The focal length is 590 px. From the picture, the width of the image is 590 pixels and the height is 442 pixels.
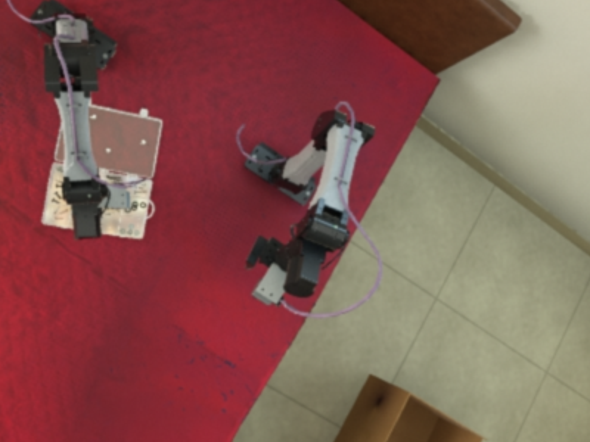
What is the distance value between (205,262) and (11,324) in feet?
1.595

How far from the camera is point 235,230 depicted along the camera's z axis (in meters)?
1.577

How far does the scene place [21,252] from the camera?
141.4 centimetres

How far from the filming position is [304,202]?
159.2 centimetres

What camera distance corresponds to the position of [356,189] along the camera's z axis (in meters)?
1.684

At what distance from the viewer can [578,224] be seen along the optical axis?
233.9 cm

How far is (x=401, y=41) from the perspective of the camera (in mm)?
1740

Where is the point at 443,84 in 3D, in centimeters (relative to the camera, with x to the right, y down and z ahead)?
(49.2, -45.3, 195.7)

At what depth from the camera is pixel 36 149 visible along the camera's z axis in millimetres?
1436

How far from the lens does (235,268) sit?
156.6 centimetres

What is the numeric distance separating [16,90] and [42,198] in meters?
0.269

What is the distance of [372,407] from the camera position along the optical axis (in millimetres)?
2039

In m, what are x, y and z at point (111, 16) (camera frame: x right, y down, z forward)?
(-0.471, -0.524, 1.506)

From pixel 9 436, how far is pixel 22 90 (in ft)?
2.725

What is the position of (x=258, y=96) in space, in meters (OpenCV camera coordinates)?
(-0.099, -0.342, 1.615)

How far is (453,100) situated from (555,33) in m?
0.546
